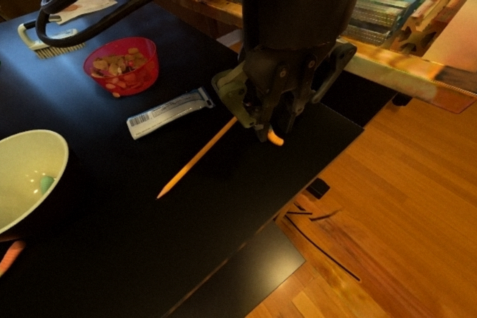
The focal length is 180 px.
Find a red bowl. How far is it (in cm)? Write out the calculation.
Location: (127, 84)
Edges: (85, 73), (158, 61)
Apparent size = sqrt((158 - 85)^2 + (73 - 61)^2) = 74 px
Physical size: about 11.6 cm
Distance from the camera = focal length * physical size / apparent size = 180 * 11.6 / 74 = 28.2 cm
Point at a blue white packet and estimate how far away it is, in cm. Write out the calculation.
Location: (182, 107)
Edges: (130, 131), (208, 94)
Apparent size = sqrt((208 - 130)^2 + (131 - 94)^2) = 86 px
Physical size: about 13.0 cm
Distance from the camera = focal length * physical size / apparent size = 180 * 13.0 / 86 = 27.2 cm
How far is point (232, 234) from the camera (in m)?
0.182
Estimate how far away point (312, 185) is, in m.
0.839
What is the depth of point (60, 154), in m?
0.213
